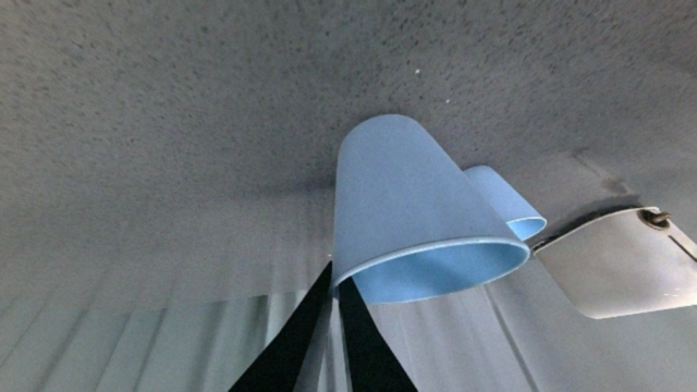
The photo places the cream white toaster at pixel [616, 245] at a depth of 37.7 centimeters.
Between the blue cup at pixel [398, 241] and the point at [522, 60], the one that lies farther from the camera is the point at [522, 60].
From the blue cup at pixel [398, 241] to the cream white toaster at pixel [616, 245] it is 57.3 centimeters.
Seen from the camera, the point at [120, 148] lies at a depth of 18.3 centimeters.
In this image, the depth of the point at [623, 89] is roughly 19.8 centimeters.
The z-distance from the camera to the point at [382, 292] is 11.9 centimeters.
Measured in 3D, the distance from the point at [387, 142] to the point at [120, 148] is 23.6 centimeters.
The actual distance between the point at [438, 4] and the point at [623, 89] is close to 21.7 centimeters.
